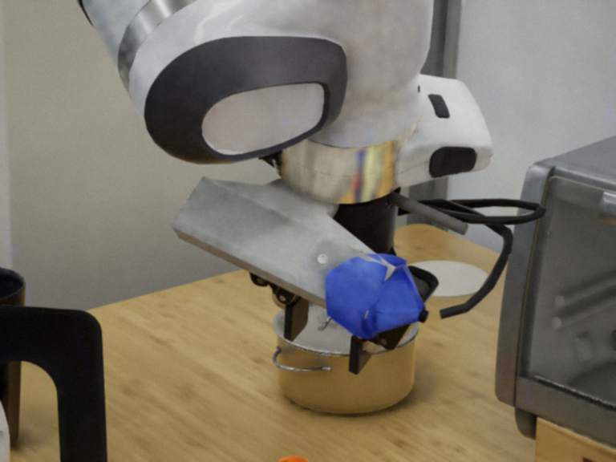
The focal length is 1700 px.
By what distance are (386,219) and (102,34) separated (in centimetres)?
21.1

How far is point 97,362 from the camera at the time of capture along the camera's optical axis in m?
1.189

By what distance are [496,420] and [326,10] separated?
0.560 m

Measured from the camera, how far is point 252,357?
1479mm

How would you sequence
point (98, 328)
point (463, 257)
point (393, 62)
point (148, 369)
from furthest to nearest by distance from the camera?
point (463, 257)
point (148, 369)
point (98, 328)
point (393, 62)

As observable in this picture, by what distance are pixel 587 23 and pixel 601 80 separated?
5.6 centimetres

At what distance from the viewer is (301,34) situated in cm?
89.9

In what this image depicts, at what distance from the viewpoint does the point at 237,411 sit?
4.529 ft

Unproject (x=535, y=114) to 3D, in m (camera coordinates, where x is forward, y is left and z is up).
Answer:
(1.705, -0.228, 0.117)

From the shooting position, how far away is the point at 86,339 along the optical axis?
3.884 ft

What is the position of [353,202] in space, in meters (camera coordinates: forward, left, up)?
(1.001, -0.027, 0.017)

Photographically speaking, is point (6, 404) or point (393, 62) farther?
point (6, 404)

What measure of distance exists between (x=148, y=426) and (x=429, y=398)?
0.766 ft

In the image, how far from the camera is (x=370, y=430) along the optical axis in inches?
53.13

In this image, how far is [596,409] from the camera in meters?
1.183

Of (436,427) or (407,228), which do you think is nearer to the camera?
(436,427)

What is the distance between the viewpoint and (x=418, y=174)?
1.009 metres
